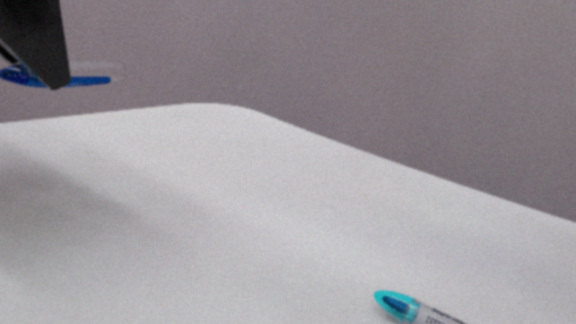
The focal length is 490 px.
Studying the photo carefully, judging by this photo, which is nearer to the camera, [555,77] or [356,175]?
[356,175]

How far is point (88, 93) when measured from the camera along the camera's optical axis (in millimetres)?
1380

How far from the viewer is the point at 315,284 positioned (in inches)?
7.79

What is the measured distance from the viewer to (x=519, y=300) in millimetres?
200

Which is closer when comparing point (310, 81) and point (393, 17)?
point (393, 17)

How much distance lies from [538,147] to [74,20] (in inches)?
47.49

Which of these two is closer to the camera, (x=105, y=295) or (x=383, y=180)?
(x=105, y=295)

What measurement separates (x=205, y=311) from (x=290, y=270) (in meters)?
0.04

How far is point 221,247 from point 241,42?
777 millimetres

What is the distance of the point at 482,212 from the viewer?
0.961 feet

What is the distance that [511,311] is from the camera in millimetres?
192

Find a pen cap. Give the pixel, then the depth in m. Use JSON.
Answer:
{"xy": [97, 76], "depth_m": 0.278}

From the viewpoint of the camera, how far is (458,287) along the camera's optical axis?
0.21 meters

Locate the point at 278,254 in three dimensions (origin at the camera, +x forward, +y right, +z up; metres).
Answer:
(0.219, -0.004, -0.042)

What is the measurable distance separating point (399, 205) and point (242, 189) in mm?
94

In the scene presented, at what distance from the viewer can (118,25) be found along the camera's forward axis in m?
1.22

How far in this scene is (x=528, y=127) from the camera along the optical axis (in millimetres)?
621

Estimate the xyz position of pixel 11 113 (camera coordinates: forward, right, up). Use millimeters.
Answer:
(1770, -961, 166)
